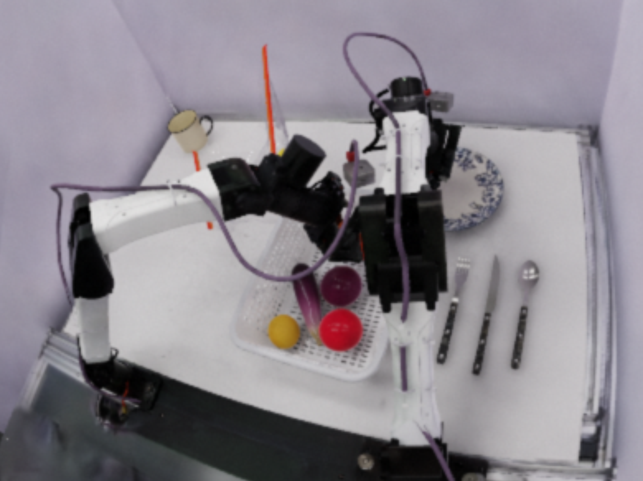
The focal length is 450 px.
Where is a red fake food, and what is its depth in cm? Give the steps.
Position in the image: (340, 325)
Endpoints: (321, 339), (360, 320)
Apparent size = √((360 − 321)² + (339 − 320)²) = 43 px
Real size ≈ 7.3 cm
Distance = focal length × real size ÷ apparent size = 450 × 7.3 ÷ 43 = 76.4 cm
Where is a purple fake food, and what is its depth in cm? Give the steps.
Position in the image: (338, 285)
Endpoints: (326, 272), (355, 301)
Apparent size = √((355 − 326)² + (301 − 272)²) = 41 px
Real size ≈ 7.4 cm
Distance = focal length × real size ÷ apparent size = 450 × 7.4 ÷ 41 = 81.2 cm
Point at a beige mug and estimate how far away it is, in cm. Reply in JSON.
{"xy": [187, 124], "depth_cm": 122.8}
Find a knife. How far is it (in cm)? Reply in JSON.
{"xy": [478, 363], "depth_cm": 68.1}
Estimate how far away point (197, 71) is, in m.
1.174
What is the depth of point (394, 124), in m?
0.584
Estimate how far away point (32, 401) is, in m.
0.799
